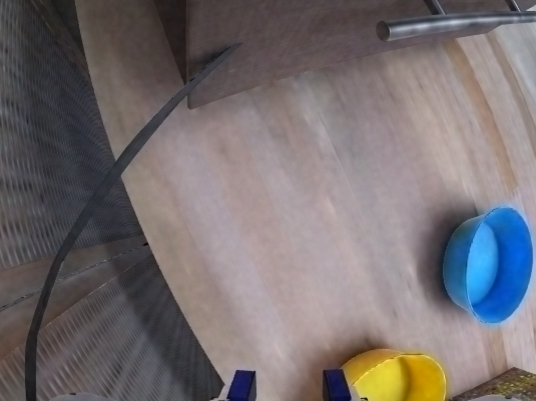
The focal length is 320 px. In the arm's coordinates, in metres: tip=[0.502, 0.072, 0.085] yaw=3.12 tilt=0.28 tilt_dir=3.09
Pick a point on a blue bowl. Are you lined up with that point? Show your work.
Blue bowl: pixel (481, 256)
Going straight down, the gripper lands at: (265, 342)
Gap right in the picture ≈ 0.237 m
Gap up in the picture ≈ 0.055 m
Picture right, in the arm's axes = (cos(yaw), sin(yaw)) = (cos(3.12), sin(3.12)) = (-1.000, 0.022)
Picture up, in the arm's axes = (-sin(yaw), cos(yaw)) = (-0.022, -1.000)
Move = gap right * picture right + gap up * picture up = 0.237 * (-1.000, 0.022) + 0.055 * (-0.022, -1.000) = (-0.238, -0.050) m
Goal = tip + move = (0.502, 0.072) + (-0.238, -0.050) = (0.264, 0.022) m
Distance to move = sqrt((-0.238)^2 + (-0.050)^2) = 0.243 m
Lined up (within 0.02 m)? 0.243 >= 0.02, so no
